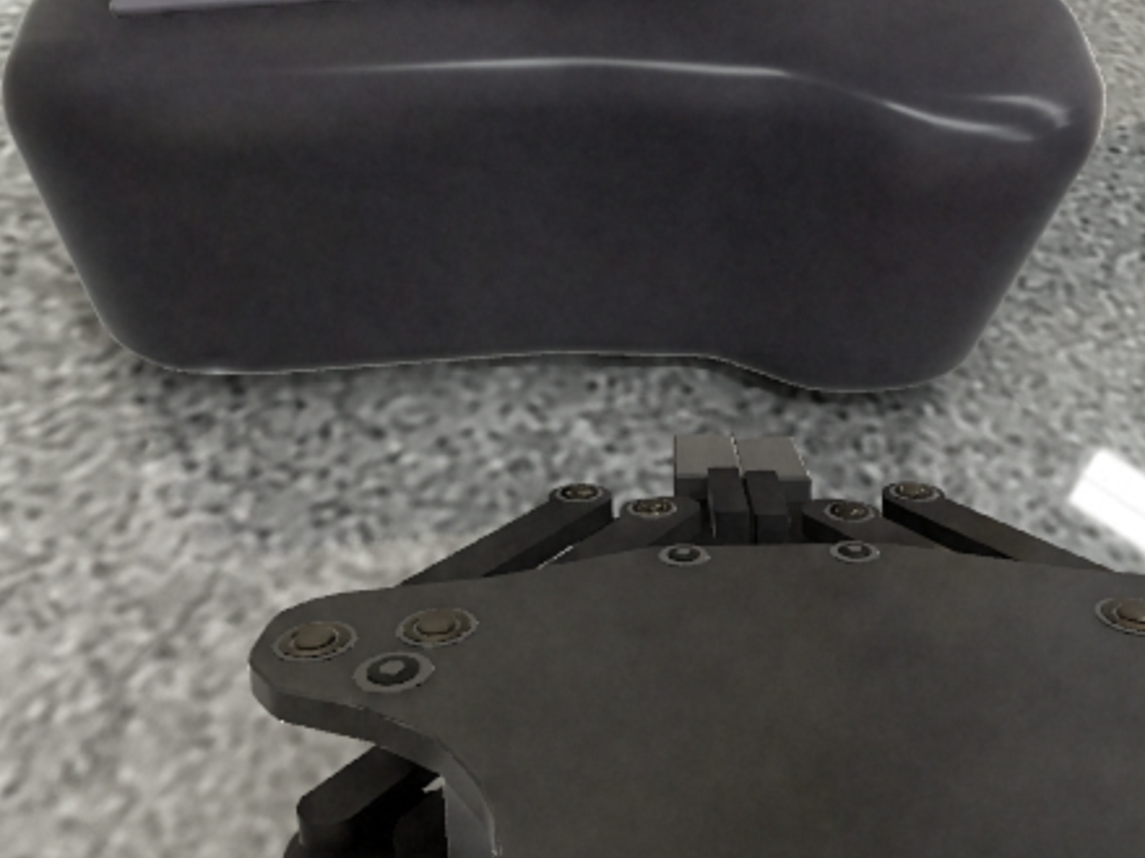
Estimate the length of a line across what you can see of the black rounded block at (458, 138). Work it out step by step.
Real span ≈ 15.6 cm
Edges: (7, 126), (1089, 157)
Span in the image = √((1089 - 7)² + (157 - 126)²) = 1082 px
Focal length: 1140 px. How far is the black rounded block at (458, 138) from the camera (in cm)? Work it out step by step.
Distance from the camera = focal length × real span / span in the image = 1140 × 15.6 / 1082 = 16.4 cm
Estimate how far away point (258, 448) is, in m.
0.21
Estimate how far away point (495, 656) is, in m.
0.09
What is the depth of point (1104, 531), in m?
0.22
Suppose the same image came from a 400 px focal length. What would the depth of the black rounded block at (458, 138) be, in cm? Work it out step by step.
Distance from the camera = focal length × real span / span in the image = 400 × 15.6 / 1082 = 5.8 cm
